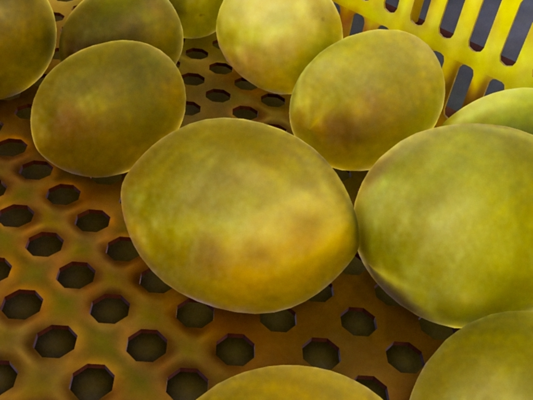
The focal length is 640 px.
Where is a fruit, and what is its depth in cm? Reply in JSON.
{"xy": [280, 196], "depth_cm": 17.2}
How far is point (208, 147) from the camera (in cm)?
17.9
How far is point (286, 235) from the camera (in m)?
0.172
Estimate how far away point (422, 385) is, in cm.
15.6
